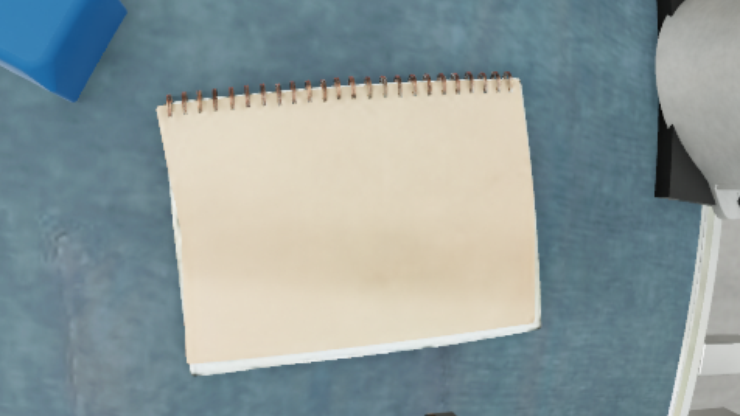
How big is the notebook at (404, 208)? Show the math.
True size ≈ 20.8 cm
Opposite edges: (174, 236), (533, 193)
Size in pixels = √((533 - 174)² + (236 - 193)²) = 362 px
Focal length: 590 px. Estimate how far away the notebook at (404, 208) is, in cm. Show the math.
Distance from the camera = focal length × true size / size in pixels = 590 × 20.8 / 362 = 33.9 cm
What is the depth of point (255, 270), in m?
0.323
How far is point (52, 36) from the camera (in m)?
0.253
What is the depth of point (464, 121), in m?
0.322
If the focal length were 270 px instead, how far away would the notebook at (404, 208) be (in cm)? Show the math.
Distance from the camera = focal length × true size / size in pixels = 270 × 20.8 / 362 = 15.5 cm
